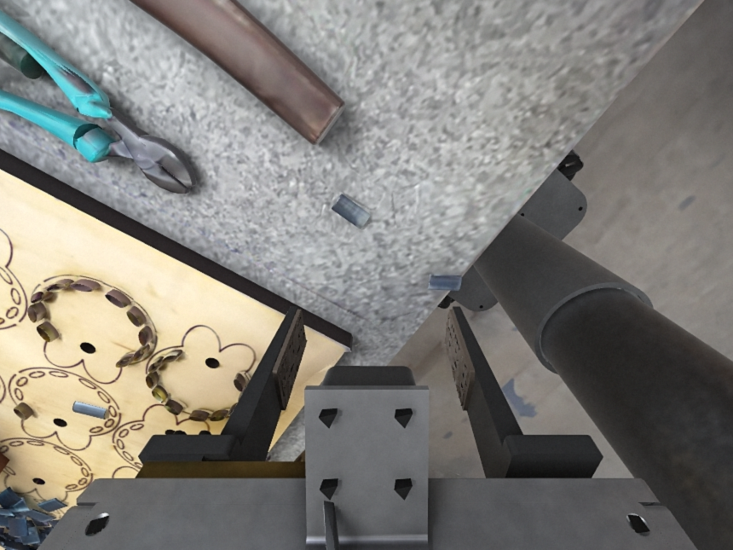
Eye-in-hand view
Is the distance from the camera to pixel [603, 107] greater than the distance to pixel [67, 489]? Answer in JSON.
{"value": false}
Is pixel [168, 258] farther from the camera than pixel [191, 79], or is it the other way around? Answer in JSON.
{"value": "pixel [168, 258]"}
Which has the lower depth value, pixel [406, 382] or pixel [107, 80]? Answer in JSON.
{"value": "pixel [406, 382]"}
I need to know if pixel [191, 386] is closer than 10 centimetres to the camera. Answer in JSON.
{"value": false}
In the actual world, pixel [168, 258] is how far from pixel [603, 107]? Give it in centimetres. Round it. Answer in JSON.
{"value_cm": 29}
